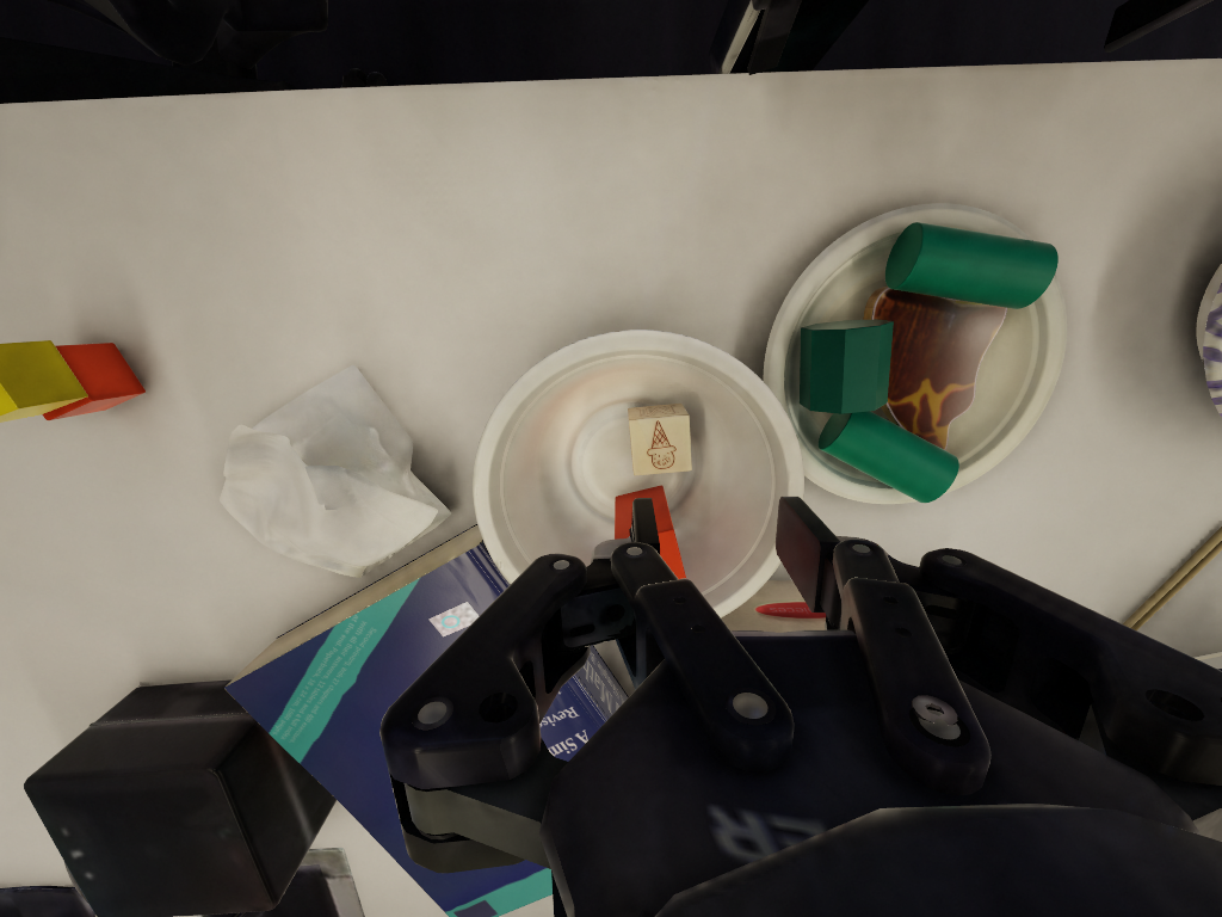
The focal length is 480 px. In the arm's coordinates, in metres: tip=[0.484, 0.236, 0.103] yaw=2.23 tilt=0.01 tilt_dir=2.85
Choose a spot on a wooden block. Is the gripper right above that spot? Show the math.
Wooden block: at (661, 443)
Going straight down, the gripper lands at: (684, 455)
Offset right in the image ≈ -0.012 m
Offset up in the image ≈ 0.006 m
Image right, in the arm's axes = (cos(yaw), sin(yaw)) = (cos(2.23), sin(2.23)) = (-0.612, 0.790)
Image up, in the arm's axes = (-sin(yaw), cos(yaw)) = (-0.790, -0.612)
Move = offset right · image right + offset up · image up = -0.012 · (-0.612, 0.790) + 0.006 · (-0.790, -0.612) = (0.003, -0.013) m
Target = tip + move = (0.484, 0.236) + (0.003, -0.013) = (0.487, 0.223) m
Length of the move = √(0.003² + (-0.013)²) = 0.013 m
Lined up (within 0.02 m)? 0.013 < 0.02, so yes
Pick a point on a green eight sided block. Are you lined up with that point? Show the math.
Green eight sided block: at (846, 351)
Going straight down, the gripper lands at: (684, 455)
Offset right in the image ≈ 0.074 m
Offset up in the image ≈ 0.049 m
Image right, in the arm's axes = (cos(yaw), sin(yaw)) = (cos(2.23), sin(2.23)) = (-0.612, 0.790)
Image up, in the arm's axes = (-sin(yaw), cos(yaw)) = (-0.790, -0.612)
Move = offset right · image right + offset up · image up = 0.074 · (-0.612, 0.790) + 0.049 · (-0.790, -0.612) = (-0.084, 0.028) m
Target = tip + move = (0.484, 0.236) + (-0.084, 0.028) = (0.400, 0.264) m
Length of the move = √((-0.084)² + 0.028²) = 0.089 m
Lined up (within 0.02 m)? 0.089 ≥ 0.02, so no
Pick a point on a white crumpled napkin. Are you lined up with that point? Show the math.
White crumpled napkin: at (351, 500)
Going straight down, the gripper lands at: (684, 455)
Offset right in the image ≈ -0.162 m
Offset up in the image ≈ -0.013 m
Image right, in the arm's axes = (cos(yaw), sin(yaw)) = (cos(2.23), sin(2.23)) = (-0.612, 0.790)
Image up, in the arm's axes = (-sin(yaw), cos(yaw)) = (-0.790, -0.612)
Move = offset right · image right + offset up · image up = -0.162 · (-0.612, 0.790) + (-0.013) · (-0.790, -0.612) = (0.109, -0.120) m
Target = tip + move = (0.484, 0.236) + (0.109, -0.120) = (0.593, 0.116) m
Length of the move = √(0.109² + (-0.120)²) = 0.162 m
Lined up (within 0.02 m)? 0.162 ≥ 0.02, so no
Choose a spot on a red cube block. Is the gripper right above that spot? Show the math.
Red cube block: at (103, 393)
Going straight down, the gripper lands at: (684, 455)
Offset right in the image ≈ -0.300 m
Offset up in the image ≈ 0.039 m
Image right, in the arm's axes = (cos(yaw), sin(yaw)) = (cos(2.23), sin(2.23)) = (-0.612, 0.790)
Image up, in the arm's axes = (-sin(yaw), cos(yaw)) = (-0.790, -0.612)
Move = offset right · image right + offset up · image up = -0.300 · (-0.612, 0.790) + 0.039 · (-0.790, -0.612) = (0.153, -0.261) m
Target = tip + move = (0.484, 0.236) + (0.153, -0.261) = (0.637, -0.025) m
Length of the move = √(0.153² + (-0.261)²) = 0.303 m
Lined up (within 0.02 m)? 0.303 ≥ 0.02, so no
